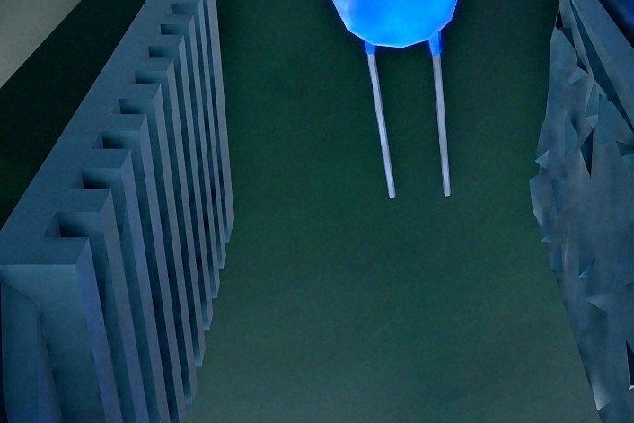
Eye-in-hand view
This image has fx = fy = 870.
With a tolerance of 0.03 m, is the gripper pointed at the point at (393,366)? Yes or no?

no

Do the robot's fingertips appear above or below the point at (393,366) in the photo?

above

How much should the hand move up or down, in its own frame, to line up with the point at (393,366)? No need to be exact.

down 0.07 m

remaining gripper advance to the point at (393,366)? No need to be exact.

approx. 0.04 m

